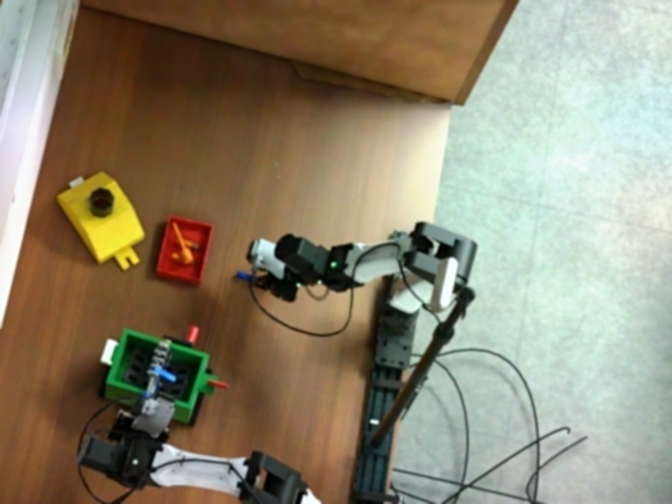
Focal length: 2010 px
Prompt: The spot at pixel 328,435 closer than 25 feet to the lens? (yes/no)
Response: yes

Prompt: Let me know the depth of the yellow guard near 119,232. Use feet.
Response: approximately 13.1 feet

Prompt: For my depth test, please say which of the spot at pixel 598,172 and the spot at pixel 354,306 is the farther object.
Response: the spot at pixel 598,172

Prompt: how far between the green toy machine near 167,352 and the spot at pixel 252,181
Use feet.
Response: approximately 1.5 feet

Prompt: Along the viewing direction, how far away is the green toy machine near 167,352 (feet)?
Response: approximately 12.6 feet

Prompt: What's the depth of the spot at pixel 271,42 in this frame (feet)?
Response: approximately 13.6 feet

Prompt: Are the camera and the spot at pixel 378,279 separated by more than 20 feet? (yes/no)
Response: no

